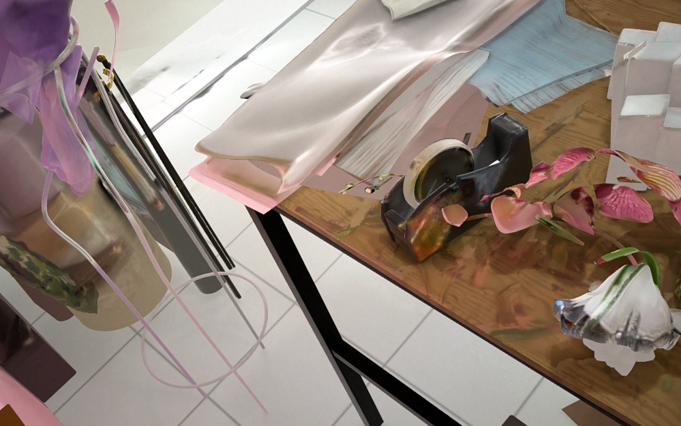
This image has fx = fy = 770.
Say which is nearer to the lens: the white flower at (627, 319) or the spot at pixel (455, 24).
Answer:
The white flower at (627, 319).
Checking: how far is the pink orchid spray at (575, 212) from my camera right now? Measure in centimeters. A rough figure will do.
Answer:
Approximately 76 centimetres.
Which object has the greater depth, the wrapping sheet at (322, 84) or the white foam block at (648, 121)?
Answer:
The wrapping sheet.
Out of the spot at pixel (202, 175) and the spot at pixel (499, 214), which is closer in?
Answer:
The spot at pixel (499, 214).
